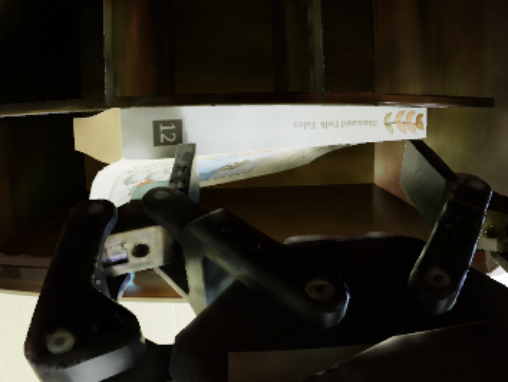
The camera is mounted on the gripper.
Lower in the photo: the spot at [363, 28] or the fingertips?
the fingertips
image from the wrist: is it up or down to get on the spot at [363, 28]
up
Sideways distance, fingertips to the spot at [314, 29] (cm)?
2cm to the right
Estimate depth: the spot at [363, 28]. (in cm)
45cm
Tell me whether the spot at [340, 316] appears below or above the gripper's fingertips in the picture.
below
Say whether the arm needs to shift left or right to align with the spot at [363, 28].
right
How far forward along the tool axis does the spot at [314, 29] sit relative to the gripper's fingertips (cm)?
7cm
